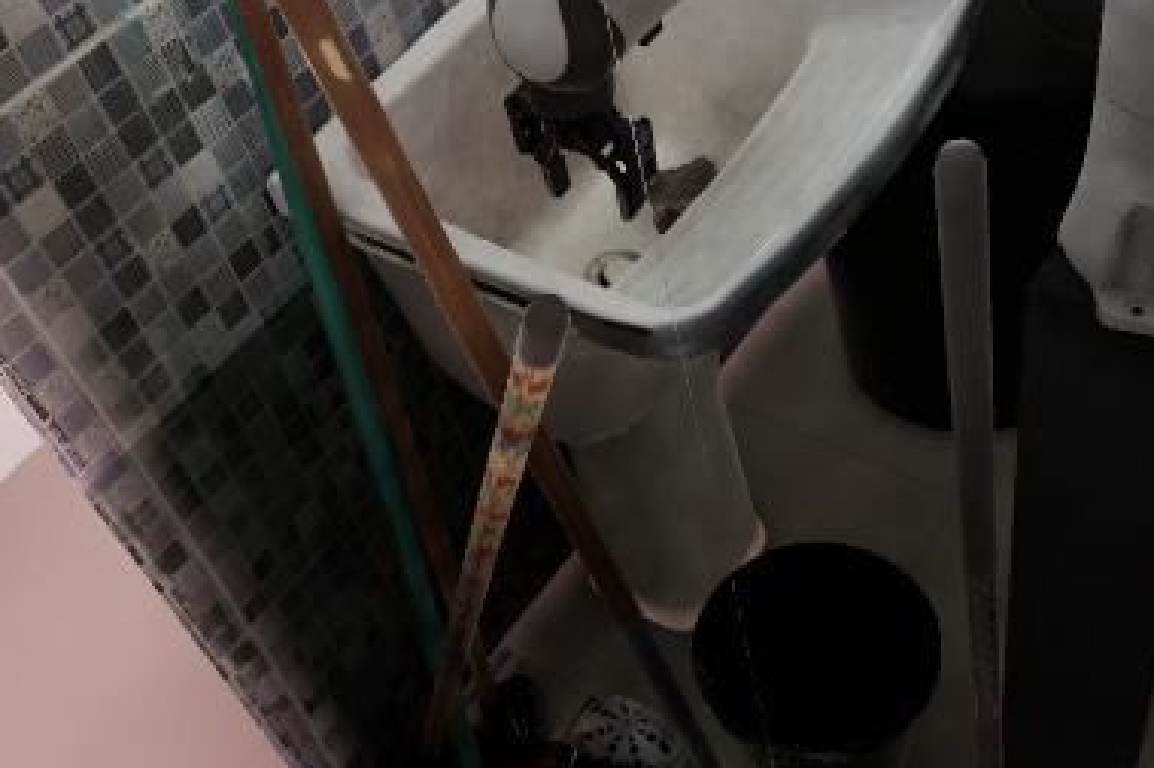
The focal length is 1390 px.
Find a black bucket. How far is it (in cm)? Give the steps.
Position in the image: (836, 751)
Edges: (738, 739), (930, 604)
Apparent span = √((930 − 738)² + (739 − 604)²) = 235 px
True span ≈ 25.0 cm
Depth = focal length × true span / apparent span = 1390 × 25.0 / 235 = 147.9 cm
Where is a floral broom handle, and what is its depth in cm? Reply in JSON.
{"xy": [523, 399], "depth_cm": 79.7}
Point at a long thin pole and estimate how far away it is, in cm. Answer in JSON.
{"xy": [970, 198], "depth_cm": 63.3}
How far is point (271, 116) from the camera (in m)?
1.11
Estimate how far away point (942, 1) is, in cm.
125.8
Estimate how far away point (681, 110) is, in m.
1.54
